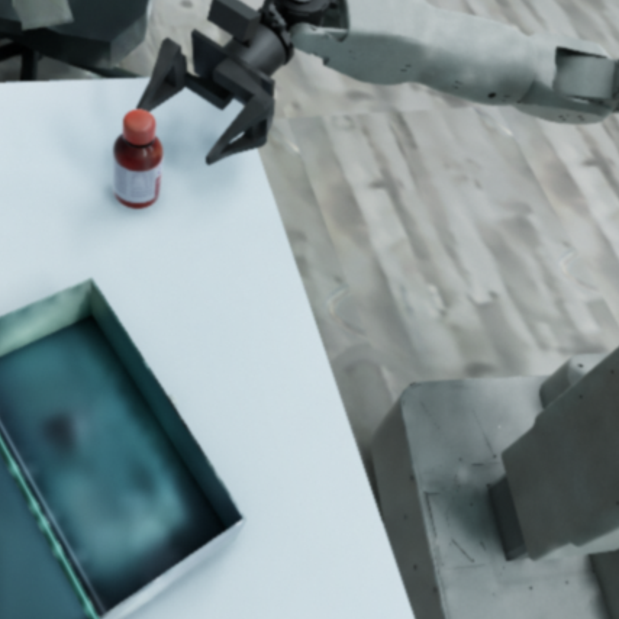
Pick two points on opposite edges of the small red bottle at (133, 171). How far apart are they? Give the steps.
Physical size ≈ 4.6 cm
Endpoints: (113, 171), (162, 171)
Apparent size = 162 − 113 = 49 px
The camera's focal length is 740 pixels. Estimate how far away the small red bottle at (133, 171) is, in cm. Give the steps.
Distance = focal length × physical size ÷ apparent size = 740 × 4.6 ÷ 49 = 69.5 cm
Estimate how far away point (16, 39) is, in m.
1.403
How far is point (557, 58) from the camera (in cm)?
100.4
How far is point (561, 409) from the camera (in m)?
0.996
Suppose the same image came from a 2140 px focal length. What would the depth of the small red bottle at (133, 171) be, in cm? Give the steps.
Distance = focal length × physical size ÷ apparent size = 2140 × 4.6 ÷ 49 = 200.9 cm
